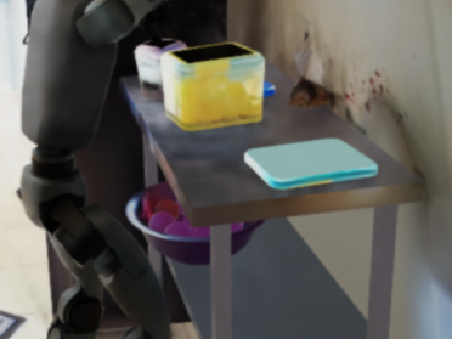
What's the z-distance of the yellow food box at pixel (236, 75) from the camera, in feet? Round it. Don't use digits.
Five feet.
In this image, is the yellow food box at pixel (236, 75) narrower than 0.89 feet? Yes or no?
Yes.
